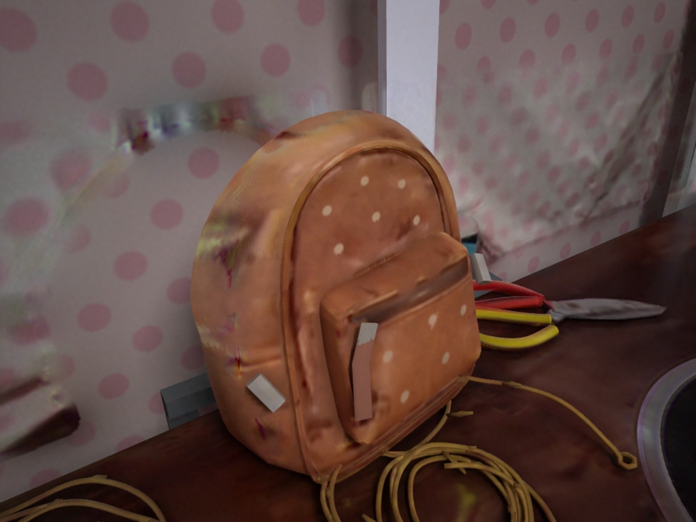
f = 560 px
Is the orange backpack located at (339, 245) more distant from the camera than 10 inches?
Yes.

Is the yellow wire coil located at (506, 475) in excess of 6.8 inches from the lens?
Yes.

I'd like the distance from the camera to the spot at (558, 436).
Roughly 15.4 inches from the viewpoint.

